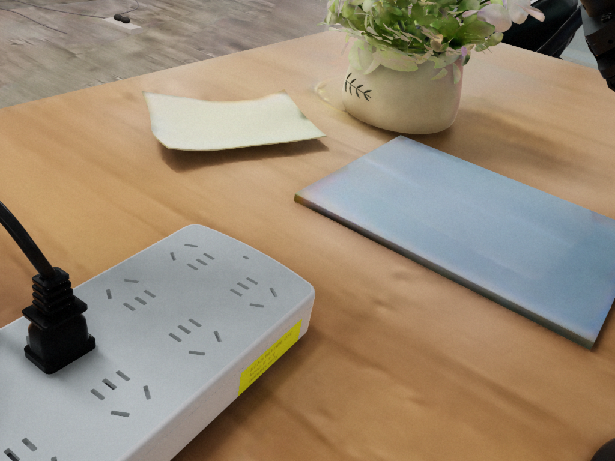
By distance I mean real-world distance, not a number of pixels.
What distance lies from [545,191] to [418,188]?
4.97 inches

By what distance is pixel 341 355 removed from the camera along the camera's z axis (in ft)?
0.99

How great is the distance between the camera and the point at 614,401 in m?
0.30

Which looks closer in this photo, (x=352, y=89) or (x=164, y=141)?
(x=164, y=141)

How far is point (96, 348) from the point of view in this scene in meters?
0.25

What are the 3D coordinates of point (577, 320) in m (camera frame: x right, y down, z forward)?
(0.163, 0.054, 0.341)

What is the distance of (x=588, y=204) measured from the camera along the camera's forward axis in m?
0.49

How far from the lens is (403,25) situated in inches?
19.76

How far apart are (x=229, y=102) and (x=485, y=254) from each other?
283 millimetres

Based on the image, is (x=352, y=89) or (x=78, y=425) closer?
(x=78, y=425)

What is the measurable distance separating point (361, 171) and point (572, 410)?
244 mm

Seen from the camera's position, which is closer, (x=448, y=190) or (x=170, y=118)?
(x=448, y=190)

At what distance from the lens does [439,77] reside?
0.53 m

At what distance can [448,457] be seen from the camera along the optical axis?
0.849 ft

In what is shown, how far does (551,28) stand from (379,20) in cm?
108.1

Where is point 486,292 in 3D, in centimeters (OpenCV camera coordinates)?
(11.3, 3.9, 35.7)

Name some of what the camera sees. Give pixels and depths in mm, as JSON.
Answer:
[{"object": "blue notebook", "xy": [458, 235], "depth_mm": 404}, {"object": "yellow sticky note", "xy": [273, 114], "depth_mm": 528}, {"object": "black power plug", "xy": [51, 313], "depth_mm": 222}]

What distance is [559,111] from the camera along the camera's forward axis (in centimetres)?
67.6
